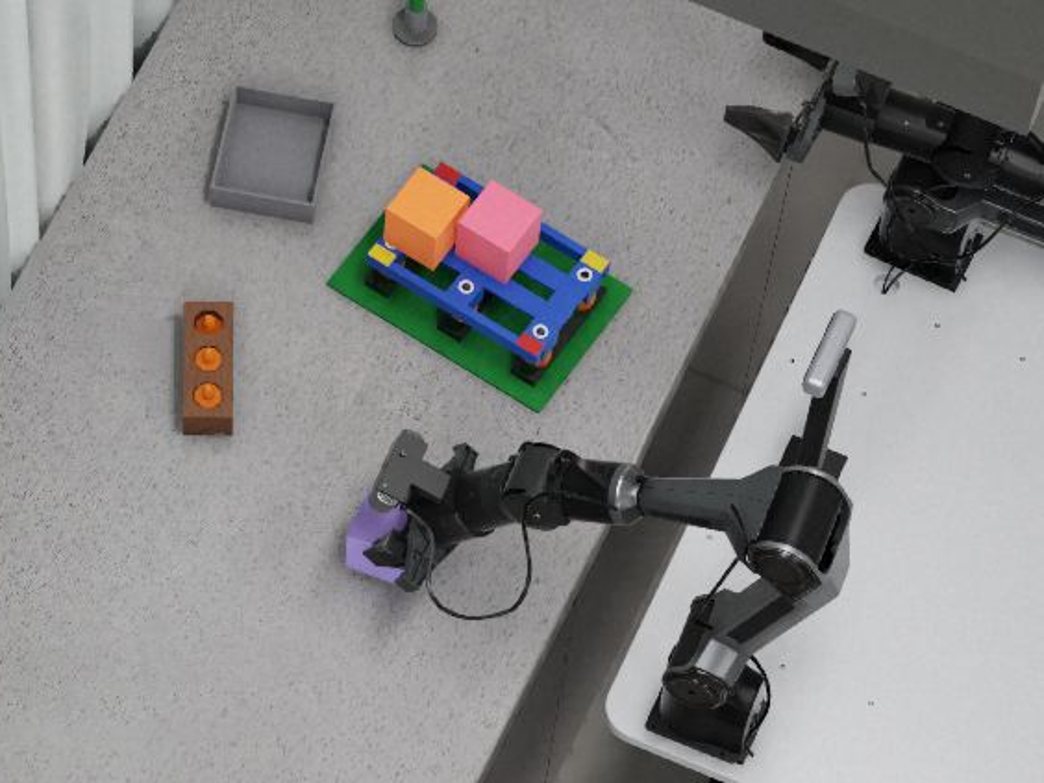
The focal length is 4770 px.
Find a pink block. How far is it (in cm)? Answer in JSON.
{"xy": [487, 228], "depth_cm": 456.5}
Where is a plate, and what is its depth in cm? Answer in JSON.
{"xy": [410, 313], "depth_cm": 465.5}
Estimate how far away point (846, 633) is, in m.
4.635
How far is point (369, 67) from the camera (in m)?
4.787
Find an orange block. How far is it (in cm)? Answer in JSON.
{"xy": [434, 204], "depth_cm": 457.4}
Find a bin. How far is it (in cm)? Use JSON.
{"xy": [274, 130], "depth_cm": 474.2}
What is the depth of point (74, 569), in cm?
451.5
